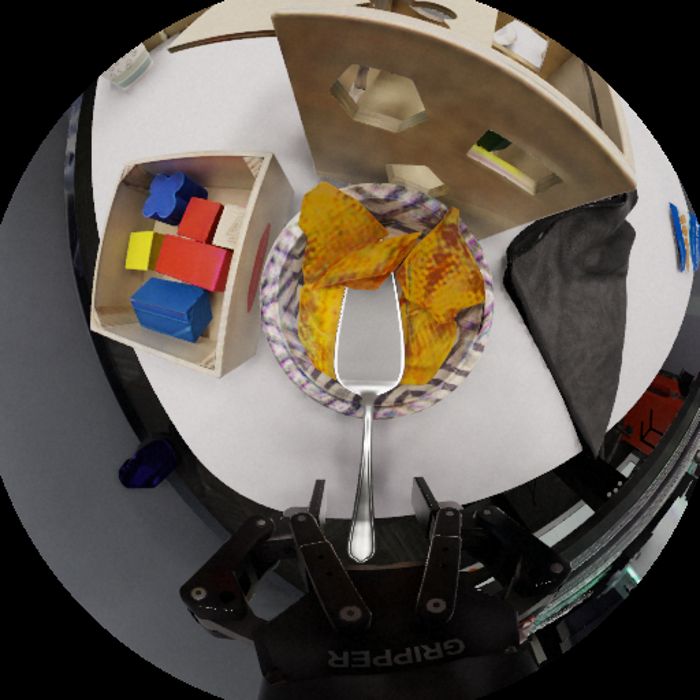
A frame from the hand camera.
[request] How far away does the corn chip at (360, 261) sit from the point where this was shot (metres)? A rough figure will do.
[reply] ~0.15 metres
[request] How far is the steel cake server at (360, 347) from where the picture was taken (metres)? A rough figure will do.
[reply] ~0.16 metres
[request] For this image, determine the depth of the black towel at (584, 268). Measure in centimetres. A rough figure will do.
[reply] ~17 centimetres
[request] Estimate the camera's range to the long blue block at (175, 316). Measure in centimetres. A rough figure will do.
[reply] ~14 centimetres
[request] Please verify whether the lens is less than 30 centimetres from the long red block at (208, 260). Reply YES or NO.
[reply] YES
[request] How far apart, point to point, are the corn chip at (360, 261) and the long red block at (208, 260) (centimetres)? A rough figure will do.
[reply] ~10 centimetres
